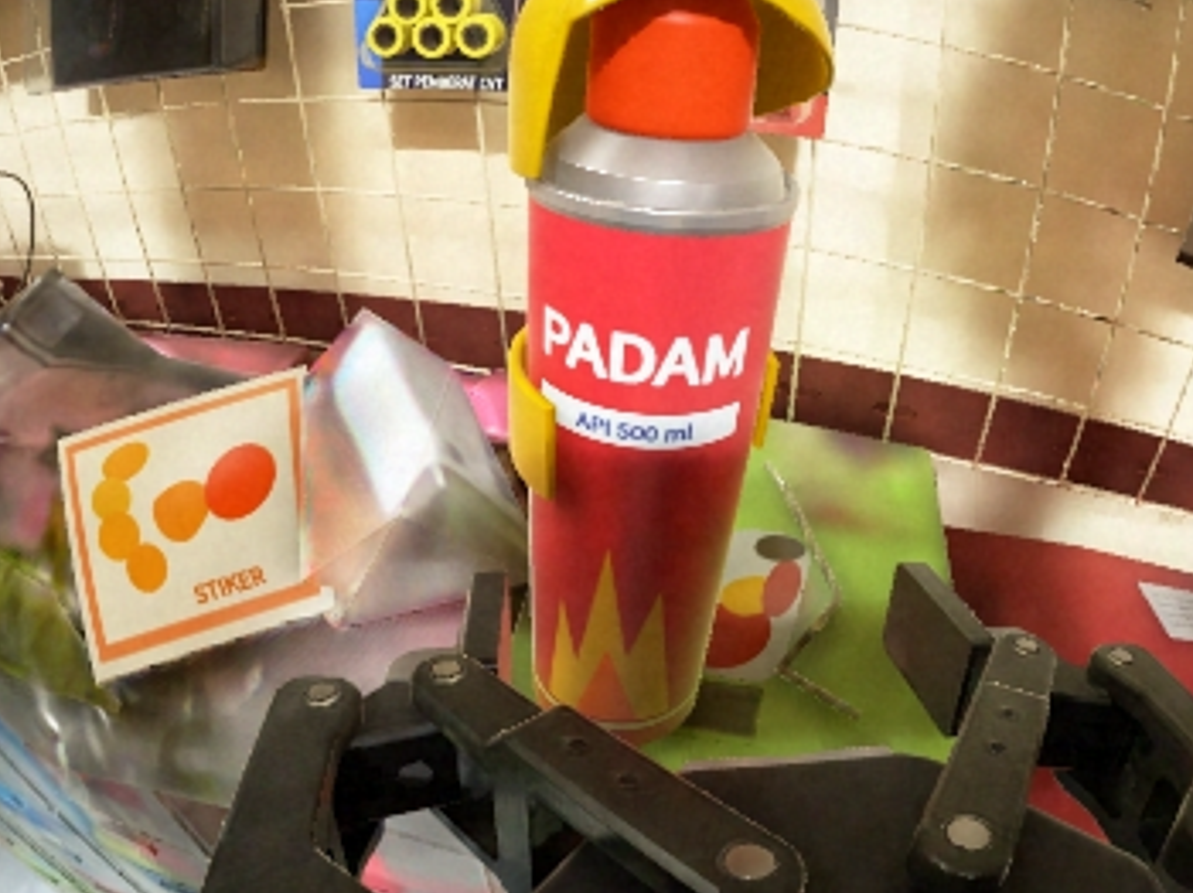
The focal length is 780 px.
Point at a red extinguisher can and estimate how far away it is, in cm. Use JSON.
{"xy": [632, 628], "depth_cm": 19.9}
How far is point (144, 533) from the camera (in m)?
0.26
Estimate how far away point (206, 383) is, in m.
0.36
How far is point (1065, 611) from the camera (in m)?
0.36
